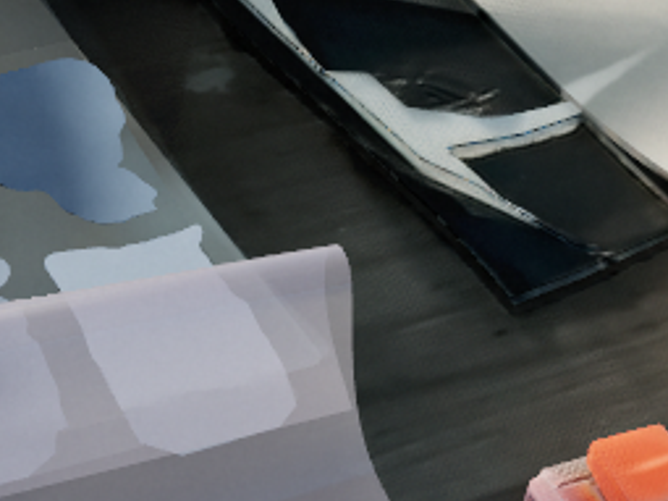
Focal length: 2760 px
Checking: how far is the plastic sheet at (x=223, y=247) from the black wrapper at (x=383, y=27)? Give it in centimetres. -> 10.9
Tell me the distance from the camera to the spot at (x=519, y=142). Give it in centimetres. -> 78.9
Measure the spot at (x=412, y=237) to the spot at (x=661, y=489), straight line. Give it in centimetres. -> 12.3
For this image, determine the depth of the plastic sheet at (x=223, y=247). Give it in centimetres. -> 74.2
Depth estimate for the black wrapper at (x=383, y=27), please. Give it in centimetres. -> 81.7
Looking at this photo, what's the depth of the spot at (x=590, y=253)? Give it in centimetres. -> 76.0
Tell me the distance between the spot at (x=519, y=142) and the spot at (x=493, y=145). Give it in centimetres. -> 0.8
